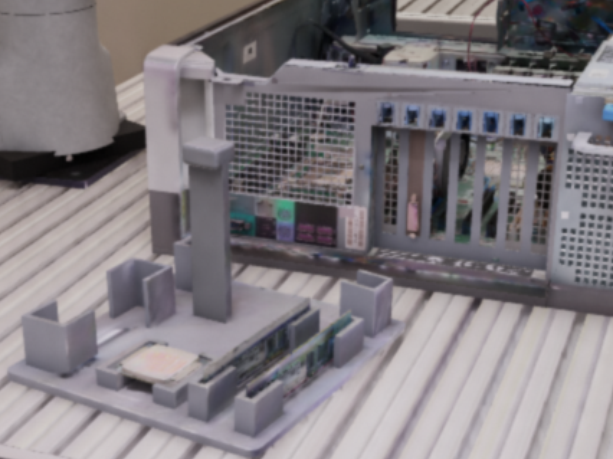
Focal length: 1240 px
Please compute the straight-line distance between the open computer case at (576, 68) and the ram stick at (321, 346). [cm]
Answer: 56.4
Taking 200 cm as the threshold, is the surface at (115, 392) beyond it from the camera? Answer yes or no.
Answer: no
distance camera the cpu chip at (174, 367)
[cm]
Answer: 83.0
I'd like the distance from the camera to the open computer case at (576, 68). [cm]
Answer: 128.4
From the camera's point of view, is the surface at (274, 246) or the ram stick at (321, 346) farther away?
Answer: surface at (274, 246)
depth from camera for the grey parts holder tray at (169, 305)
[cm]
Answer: 93.6
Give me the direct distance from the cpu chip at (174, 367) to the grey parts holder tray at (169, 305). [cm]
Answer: 11.3
